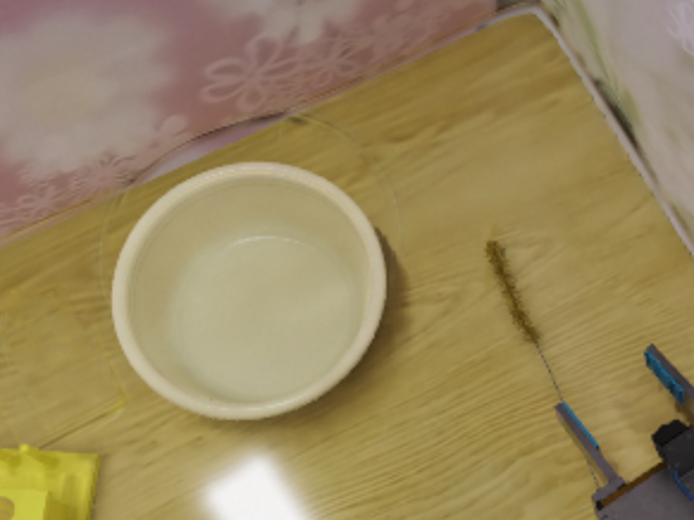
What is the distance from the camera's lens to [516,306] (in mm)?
945

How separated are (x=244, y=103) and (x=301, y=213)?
0.400 feet

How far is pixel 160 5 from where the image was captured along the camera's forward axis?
2.904 ft

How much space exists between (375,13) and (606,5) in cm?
23.9

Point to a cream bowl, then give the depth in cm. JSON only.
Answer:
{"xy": [270, 287], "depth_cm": 98.6}

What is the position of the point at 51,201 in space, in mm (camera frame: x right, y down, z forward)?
(-270, -53, 1029)

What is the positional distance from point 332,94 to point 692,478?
1.768 feet

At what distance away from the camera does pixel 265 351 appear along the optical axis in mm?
963

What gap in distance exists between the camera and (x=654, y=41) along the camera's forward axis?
779mm

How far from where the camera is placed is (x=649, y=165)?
100.2 centimetres

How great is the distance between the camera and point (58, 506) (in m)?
0.899

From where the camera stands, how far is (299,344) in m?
0.961

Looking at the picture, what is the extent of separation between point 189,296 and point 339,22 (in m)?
0.282

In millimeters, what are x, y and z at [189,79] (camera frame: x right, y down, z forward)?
(-135, -156, 966)

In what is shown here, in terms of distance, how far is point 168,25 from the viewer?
90.7 centimetres
